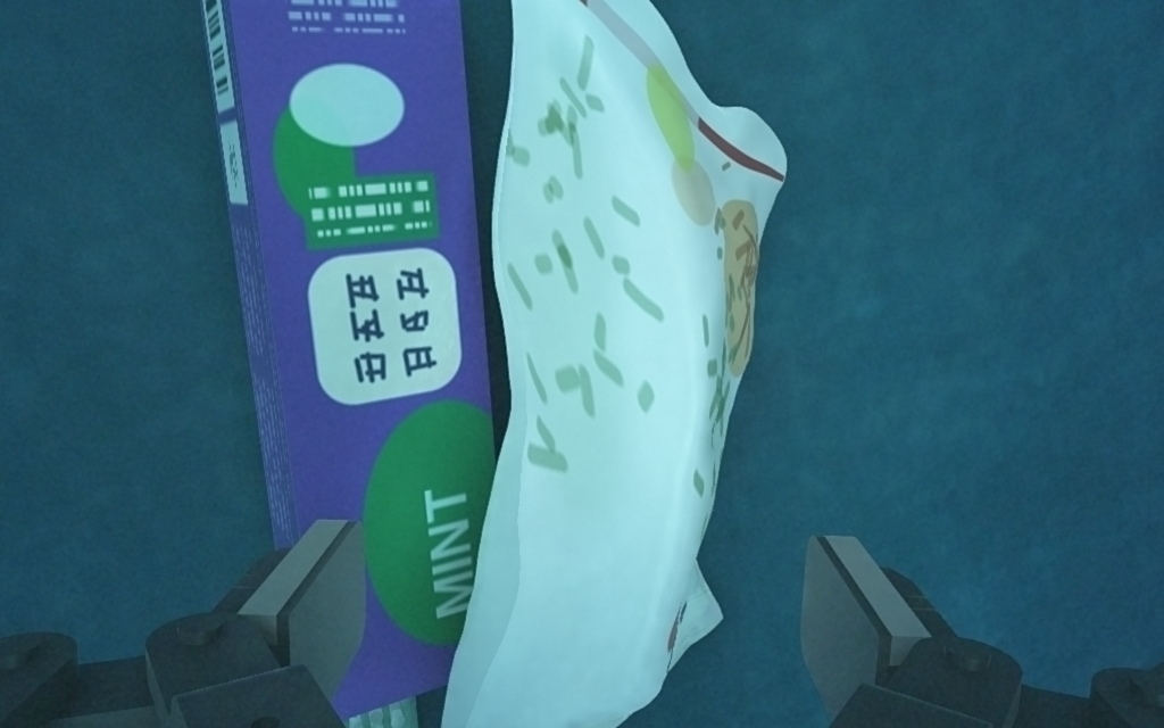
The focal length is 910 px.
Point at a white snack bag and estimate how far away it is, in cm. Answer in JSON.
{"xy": [635, 322], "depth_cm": 18.7}
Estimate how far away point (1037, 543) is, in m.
0.35
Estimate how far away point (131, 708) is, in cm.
10.0
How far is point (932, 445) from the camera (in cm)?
32.3
